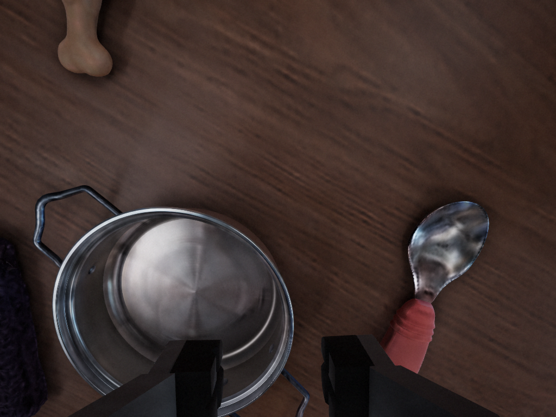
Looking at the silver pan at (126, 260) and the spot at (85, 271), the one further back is the silver pan at (126, 260).
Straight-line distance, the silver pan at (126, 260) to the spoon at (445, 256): 16 centimetres.
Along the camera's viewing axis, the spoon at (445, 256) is 14 centimetres out.
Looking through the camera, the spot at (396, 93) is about 13 centimetres away.
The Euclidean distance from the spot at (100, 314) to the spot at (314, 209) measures 12 centimetres.
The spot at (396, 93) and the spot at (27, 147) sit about 17 centimetres from each other.
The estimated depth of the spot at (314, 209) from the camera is 14 centimetres.
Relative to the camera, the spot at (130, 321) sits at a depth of 15 centimetres.
